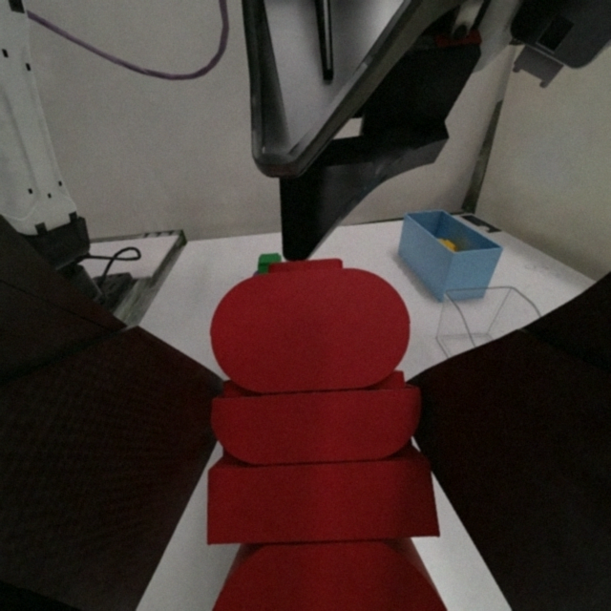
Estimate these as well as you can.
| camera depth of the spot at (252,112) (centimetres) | 7.6 |
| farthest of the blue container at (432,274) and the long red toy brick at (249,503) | blue container |
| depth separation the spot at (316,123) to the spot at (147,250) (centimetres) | 50.6 |
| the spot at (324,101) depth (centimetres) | 7.9 |
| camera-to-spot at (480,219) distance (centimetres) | 65.3 |
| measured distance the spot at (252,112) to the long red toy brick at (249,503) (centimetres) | 11.1 |
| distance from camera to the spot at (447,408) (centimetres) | 6.8 |
